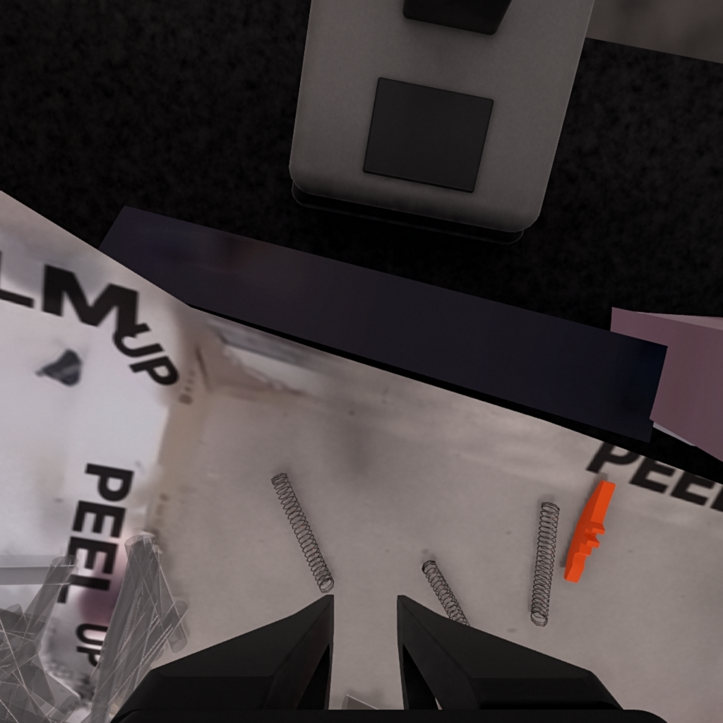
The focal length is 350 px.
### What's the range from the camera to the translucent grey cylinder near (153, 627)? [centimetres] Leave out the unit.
14.9

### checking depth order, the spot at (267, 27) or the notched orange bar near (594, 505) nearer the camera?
notched orange bar near (594, 505)

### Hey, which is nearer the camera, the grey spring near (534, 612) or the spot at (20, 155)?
grey spring near (534, 612)

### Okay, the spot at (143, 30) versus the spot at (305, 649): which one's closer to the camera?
spot at (305, 649)

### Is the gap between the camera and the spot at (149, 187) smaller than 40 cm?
No

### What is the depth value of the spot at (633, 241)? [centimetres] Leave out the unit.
81.6

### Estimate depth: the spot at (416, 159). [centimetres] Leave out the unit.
59.8

